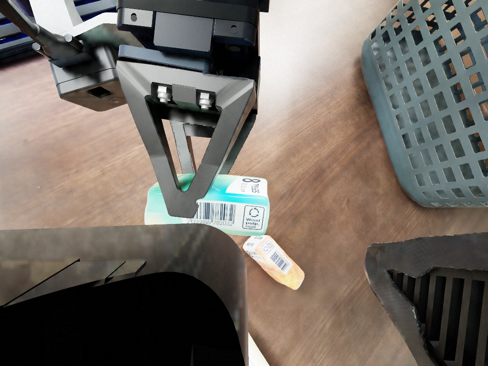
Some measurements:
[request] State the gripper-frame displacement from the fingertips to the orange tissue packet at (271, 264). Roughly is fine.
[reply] Should be 1 in to the right, 3 in down and 7 in forward.
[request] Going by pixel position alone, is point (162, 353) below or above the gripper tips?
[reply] In the shot, point (162, 353) is below the gripper tips.
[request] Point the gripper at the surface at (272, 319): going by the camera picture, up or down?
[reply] It's down.
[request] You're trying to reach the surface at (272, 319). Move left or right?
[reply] The answer is right.
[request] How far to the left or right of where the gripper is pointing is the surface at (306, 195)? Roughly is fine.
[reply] About 4 in to the right, I think.
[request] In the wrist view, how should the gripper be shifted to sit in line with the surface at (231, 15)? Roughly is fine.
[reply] Roughly 0 in to the left and 4 in up.
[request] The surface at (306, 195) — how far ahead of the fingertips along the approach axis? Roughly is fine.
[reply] About 11 in.
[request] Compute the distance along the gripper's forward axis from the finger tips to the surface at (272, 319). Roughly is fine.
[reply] I'd say 8 in.
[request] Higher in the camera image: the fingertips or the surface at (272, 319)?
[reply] In the camera image, the fingertips appear higher than the surface at (272, 319).
